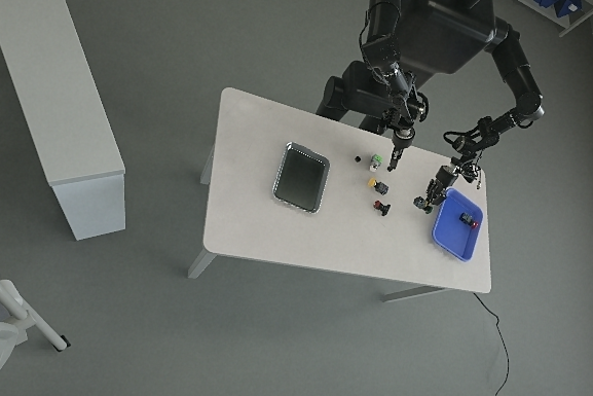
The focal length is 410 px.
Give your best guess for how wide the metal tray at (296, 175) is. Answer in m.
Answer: 0.18
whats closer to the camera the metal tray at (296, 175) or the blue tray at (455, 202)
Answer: metal tray
